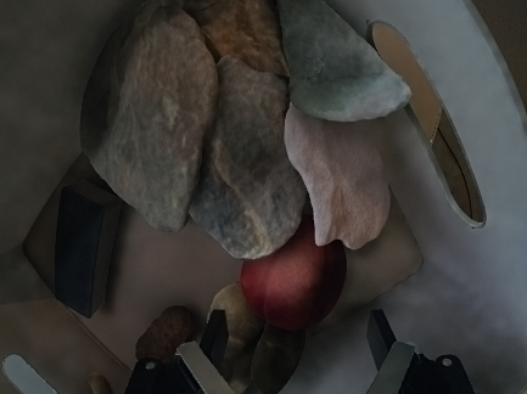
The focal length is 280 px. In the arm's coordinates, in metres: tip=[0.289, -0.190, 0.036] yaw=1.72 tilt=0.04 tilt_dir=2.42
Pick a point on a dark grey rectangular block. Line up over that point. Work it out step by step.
Dark grey rectangular block: at (91, 230)
Spot straight below the gripper: (297, 307)
Error right in the image: about -0.167 m
Error up in the image: about 0.041 m
Image right, in the arm's axes = (cos(yaw), sin(yaw)) = (cos(1.72), sin(1.72)) = (-0.149, 0.989)
Image up, in the arm's axes = (-sin(yaw), cos(yaw)) = (-0.989, -0.149)
Move = error right * image right + error up * image up = -0.167 * (-0.149, 0.989) + 0.041 * (-0.989, -0.149) = (-0.016, -0.171) m
Target = tip + move = (0.289, -0.190) + (-0.016, -0.171) = (0.273, -0.361) m
Distance to move = sqrt((-0.016)^2 + (-0.171)^2) = 0.172 m
Lined up before moving (within 0.02 m)? 0.172 >= 0.02, so no
